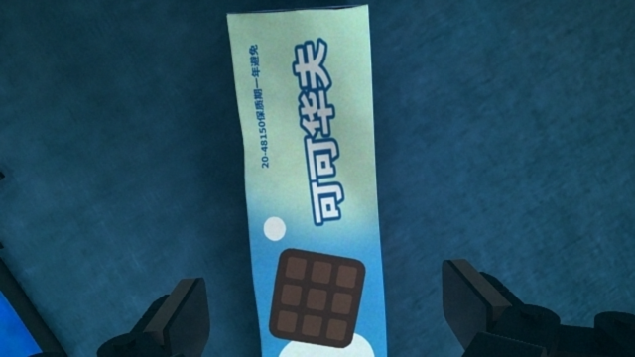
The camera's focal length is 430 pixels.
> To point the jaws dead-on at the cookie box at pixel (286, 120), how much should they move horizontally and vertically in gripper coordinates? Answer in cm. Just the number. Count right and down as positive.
(-1.4, -5.8)
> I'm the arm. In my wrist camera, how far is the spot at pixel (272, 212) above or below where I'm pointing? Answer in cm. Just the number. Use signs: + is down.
-2.1
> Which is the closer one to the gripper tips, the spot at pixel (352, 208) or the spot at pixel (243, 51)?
spot at pixel (352, 208)
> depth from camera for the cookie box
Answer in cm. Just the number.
16.9
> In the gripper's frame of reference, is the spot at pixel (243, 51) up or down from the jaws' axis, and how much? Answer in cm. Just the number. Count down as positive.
-8.4
